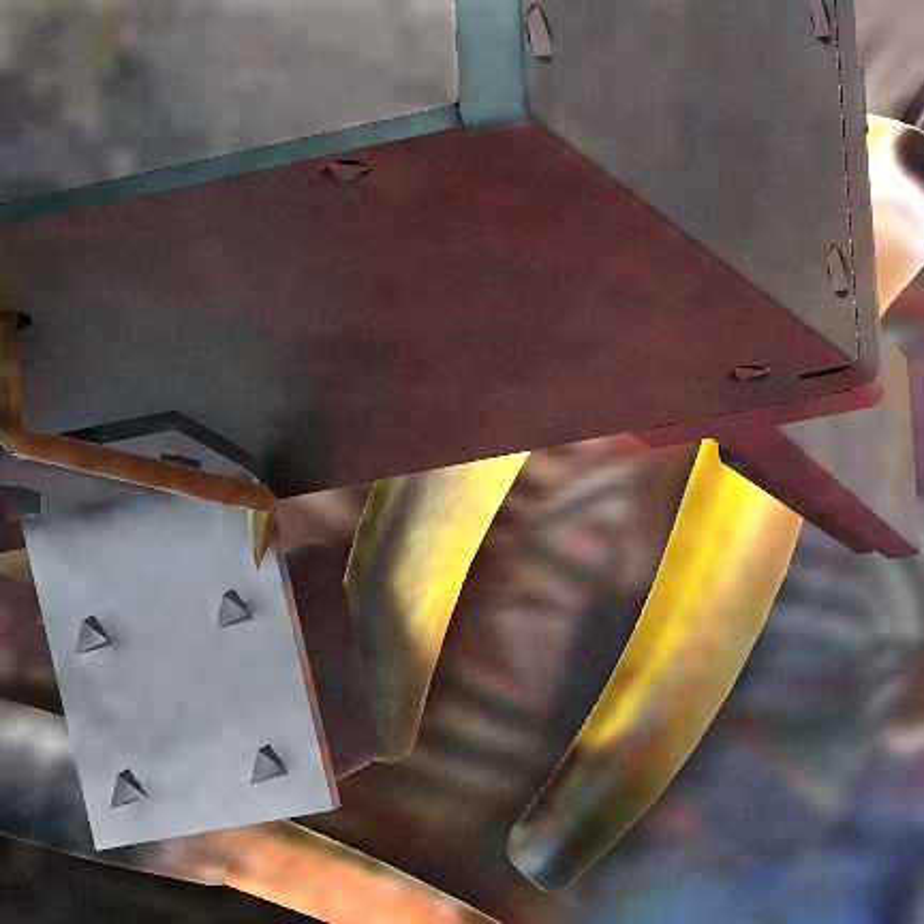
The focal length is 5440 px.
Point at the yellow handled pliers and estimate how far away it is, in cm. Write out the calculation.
Position in the image: (642, 751)
Edges: (619, 660), (718, 709)
Apparent span = √((718 - 619)² + (709 - 660)²) = 110 px
True span ≈ 1.4 cm
Distance from the camera = focal length × true span / apparent span = 5440 × 1.4 / 110 = 69.2 cm
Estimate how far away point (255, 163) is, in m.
0.469
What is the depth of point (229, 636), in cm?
54.5
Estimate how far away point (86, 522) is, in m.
0.548
